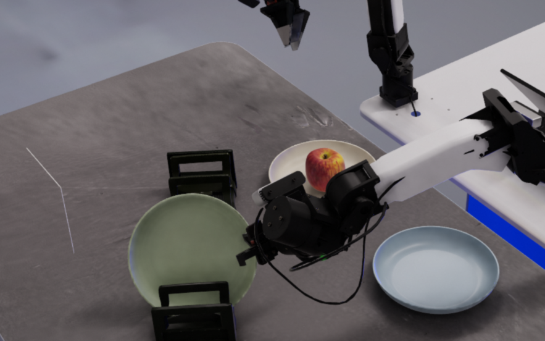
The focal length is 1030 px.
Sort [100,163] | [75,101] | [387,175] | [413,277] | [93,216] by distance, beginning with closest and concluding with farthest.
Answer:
1. [387,175]
2. [413,277]
3. [93,216]
4. [100,163]
5. [75,101]

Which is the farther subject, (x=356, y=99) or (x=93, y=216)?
(x=356, y=99)

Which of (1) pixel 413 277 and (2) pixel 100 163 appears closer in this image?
(1) pixel 413 277

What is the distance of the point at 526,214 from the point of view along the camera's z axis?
1761mm

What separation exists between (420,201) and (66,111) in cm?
74.6

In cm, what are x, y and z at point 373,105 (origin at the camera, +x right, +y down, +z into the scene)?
(20.1, -13.0, 205.3)

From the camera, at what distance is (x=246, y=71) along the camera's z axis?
2169mm

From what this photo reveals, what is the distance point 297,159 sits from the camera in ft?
6.220

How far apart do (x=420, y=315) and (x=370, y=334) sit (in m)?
0.087

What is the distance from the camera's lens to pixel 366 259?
167.9 cm

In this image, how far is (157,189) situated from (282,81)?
16.62 inches

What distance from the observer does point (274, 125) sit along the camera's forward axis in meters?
2.004

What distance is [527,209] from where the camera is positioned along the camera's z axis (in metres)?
1.769

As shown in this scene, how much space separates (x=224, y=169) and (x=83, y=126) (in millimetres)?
368

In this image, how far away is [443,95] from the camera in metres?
2.067

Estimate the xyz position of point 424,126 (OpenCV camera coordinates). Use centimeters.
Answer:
(29.3, -8.4, 198.3)

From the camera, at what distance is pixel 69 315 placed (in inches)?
63.10
